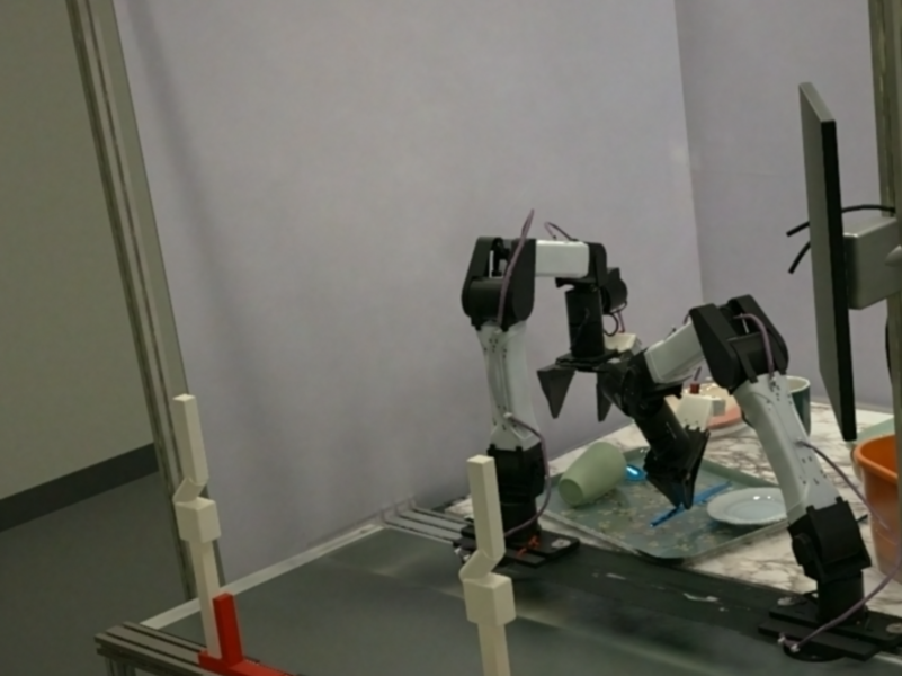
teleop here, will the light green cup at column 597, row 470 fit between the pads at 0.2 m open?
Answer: Yes.
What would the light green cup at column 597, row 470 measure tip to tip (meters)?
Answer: 0.12 m.
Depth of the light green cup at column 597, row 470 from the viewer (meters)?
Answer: It's about 3.20 m away.
